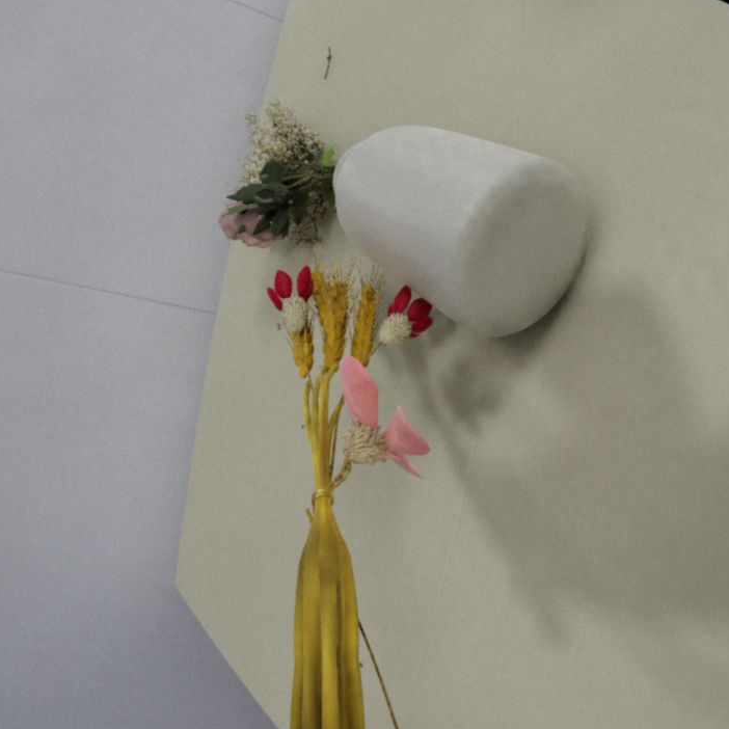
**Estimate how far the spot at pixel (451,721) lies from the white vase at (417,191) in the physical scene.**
25.3 cm

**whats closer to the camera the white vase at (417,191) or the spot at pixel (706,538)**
The spot at pixel (706,538)

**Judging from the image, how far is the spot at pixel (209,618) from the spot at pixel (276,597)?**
15.1 cm

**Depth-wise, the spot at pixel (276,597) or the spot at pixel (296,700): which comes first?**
The spot at pixel (296,700)

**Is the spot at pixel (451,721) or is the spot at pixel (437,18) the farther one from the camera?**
The spot at pixel (437,18)

